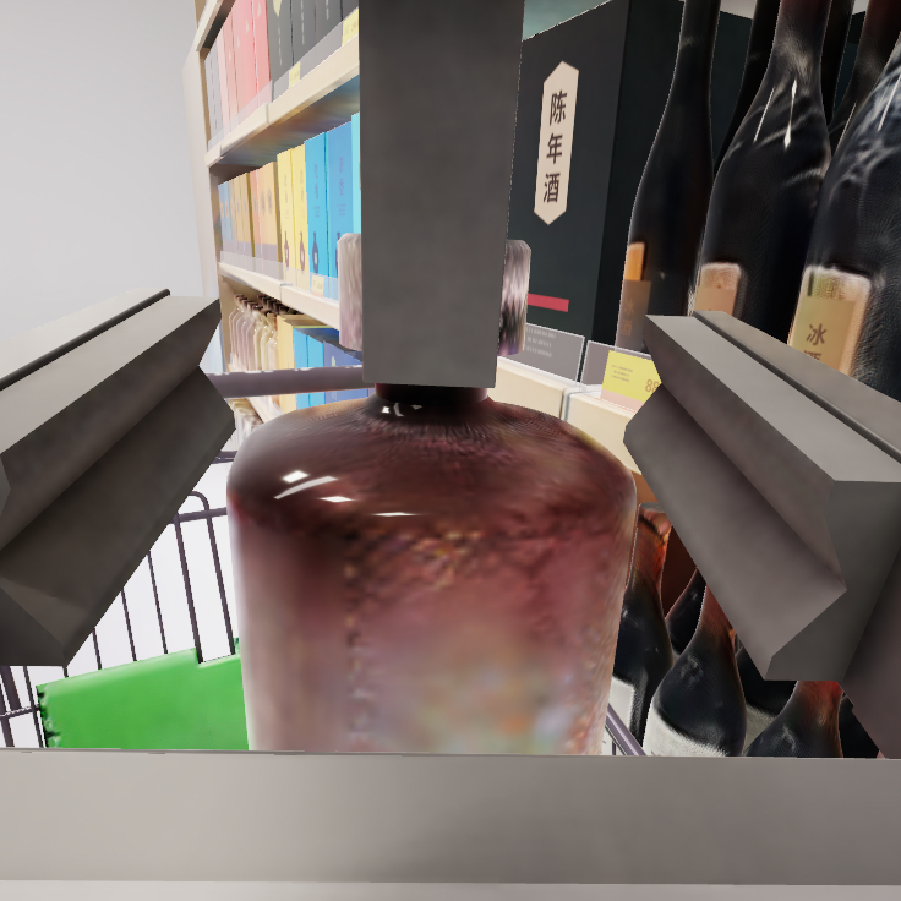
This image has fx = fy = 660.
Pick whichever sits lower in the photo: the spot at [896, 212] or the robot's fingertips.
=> the robot's fingertips
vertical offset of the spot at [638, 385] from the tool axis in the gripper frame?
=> 132 mm down
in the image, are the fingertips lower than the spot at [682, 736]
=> no
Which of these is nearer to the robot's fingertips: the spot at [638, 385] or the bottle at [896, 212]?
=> bottle at [896, 212]
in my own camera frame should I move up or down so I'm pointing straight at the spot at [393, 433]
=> down
